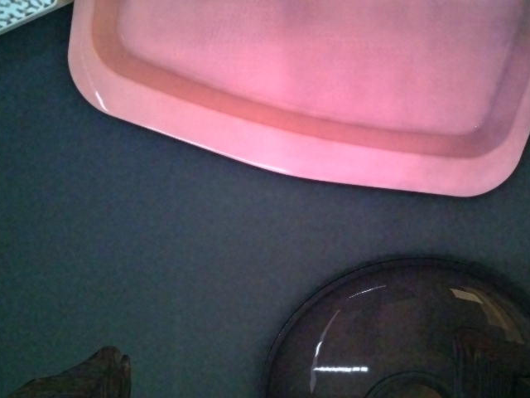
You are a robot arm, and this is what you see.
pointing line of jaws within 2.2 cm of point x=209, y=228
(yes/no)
no
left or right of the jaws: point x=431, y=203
Going by the photo, right.
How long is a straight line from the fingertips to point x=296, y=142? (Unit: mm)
I estimate 107 mm.
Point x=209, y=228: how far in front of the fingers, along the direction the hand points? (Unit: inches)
Approximately 4.5 in.
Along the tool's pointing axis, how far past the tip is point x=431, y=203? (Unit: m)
Looks like 0.114 m.
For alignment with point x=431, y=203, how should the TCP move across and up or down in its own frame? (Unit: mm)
It's 54 mm right and 20 mm down.
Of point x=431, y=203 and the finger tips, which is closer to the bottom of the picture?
The finger tips are closer to the bottom edge than point x=431, y=203.
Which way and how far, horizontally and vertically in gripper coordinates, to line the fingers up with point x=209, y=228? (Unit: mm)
Go 24 mm left and 29 mm down.
